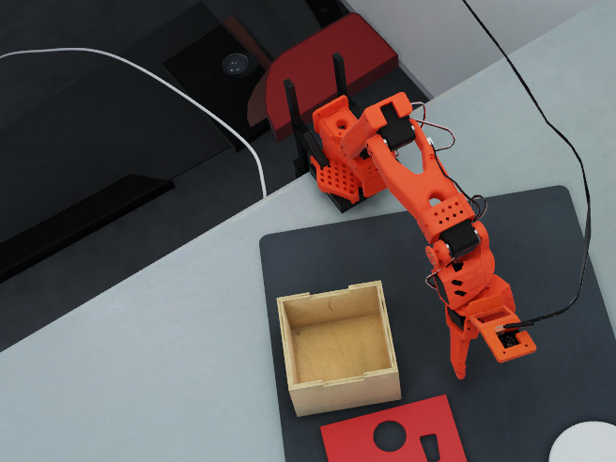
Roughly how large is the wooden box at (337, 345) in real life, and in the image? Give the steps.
Actual span ≈ 13.6 cm
Endpoints: (328, 292), (348, 408)
Span in pixels = √((348 − 328)² + (408 − 292)²) = 118 px
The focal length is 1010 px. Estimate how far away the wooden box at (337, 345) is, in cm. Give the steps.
Depth = focal length × actual span ÷ span in pixels = 1010 × 13.6 ÷ 118 = 116.4 cm
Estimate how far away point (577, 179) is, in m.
1.301
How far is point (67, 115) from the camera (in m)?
2.384
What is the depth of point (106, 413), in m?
1.197
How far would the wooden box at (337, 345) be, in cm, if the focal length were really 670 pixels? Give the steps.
Depth = focal length × actual span ÷ span in pixels = 670 × 13.6 ÷ 118 = 77.2 cm
